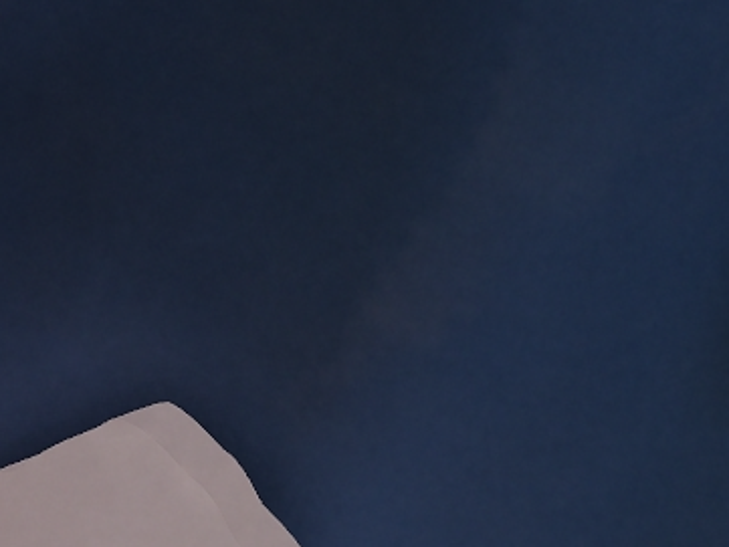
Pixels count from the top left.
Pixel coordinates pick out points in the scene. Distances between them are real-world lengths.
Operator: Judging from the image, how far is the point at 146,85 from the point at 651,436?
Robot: Just about 5.0 centimeters.
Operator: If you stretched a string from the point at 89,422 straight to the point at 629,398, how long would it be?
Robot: Roughly 4.3 centimeters.
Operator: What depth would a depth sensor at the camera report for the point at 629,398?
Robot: The point at 629,398 sits about 9.8 centimeters away.
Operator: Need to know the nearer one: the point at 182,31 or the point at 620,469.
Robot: The point at 182,31 is closer.
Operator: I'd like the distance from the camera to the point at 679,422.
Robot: 10.0 centimeters, roughly.
